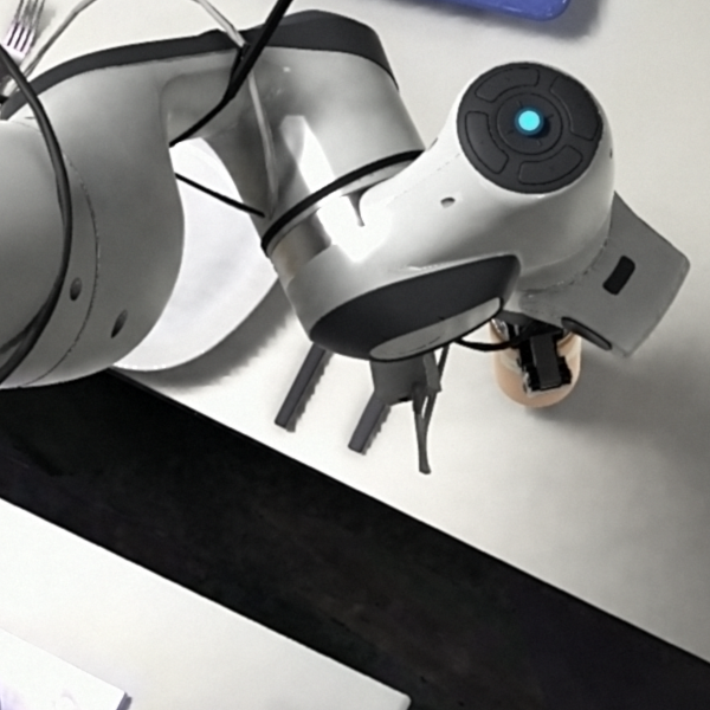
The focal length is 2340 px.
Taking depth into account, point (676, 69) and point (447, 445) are 0.31 metres apart.
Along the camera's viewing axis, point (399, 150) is 1.15 metres out.
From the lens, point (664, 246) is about 1.24 metres away.
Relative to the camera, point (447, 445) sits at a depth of 1.58 metres.
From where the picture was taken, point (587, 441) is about 1.57 metres away.
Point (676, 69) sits 1.63 metres from the camera.
